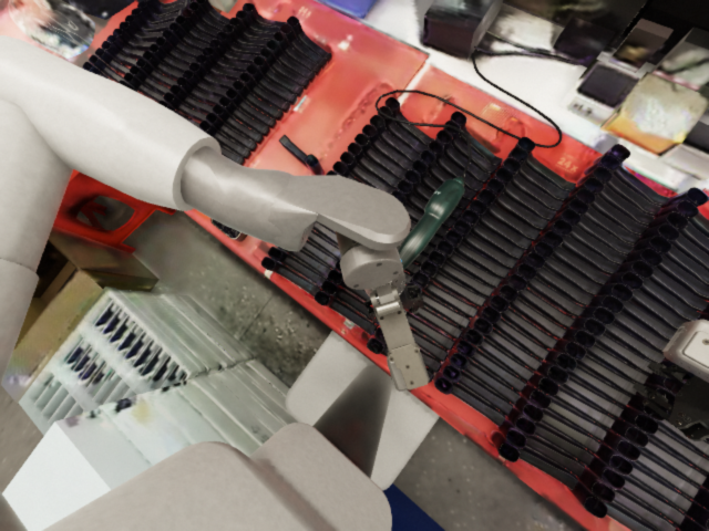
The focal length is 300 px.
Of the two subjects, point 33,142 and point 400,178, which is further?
point 400,178

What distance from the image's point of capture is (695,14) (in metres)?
0.55

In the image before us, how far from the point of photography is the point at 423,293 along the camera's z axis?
1.961 feet

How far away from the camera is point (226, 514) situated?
194 mm

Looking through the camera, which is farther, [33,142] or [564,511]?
[564,511]

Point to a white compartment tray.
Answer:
(59, 398)

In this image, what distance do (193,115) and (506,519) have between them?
1749mm

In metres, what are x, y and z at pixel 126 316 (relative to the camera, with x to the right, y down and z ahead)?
(-0.834, 0.189, 1.094)

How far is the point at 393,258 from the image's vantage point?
26.5 centimetres

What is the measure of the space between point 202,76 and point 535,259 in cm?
90.8

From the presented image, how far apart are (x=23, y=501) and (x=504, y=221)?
1.12 meters

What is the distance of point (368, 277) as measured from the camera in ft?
0.92

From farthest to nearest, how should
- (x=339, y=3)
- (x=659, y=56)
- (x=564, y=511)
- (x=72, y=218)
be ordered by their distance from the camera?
(x=72, y=218), (x=339, y=3), (x=659, y=56), (x=564, y=511)

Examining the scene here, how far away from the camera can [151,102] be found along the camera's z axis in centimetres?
25.6

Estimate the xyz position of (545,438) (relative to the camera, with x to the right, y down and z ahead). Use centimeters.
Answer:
(33.6, 30.5, 52.5)

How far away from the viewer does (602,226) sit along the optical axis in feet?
1.86

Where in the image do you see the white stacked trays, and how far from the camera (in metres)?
[214,414], 0.925 metres

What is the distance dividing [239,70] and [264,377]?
1.15 meters

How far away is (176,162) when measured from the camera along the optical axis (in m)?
0.25
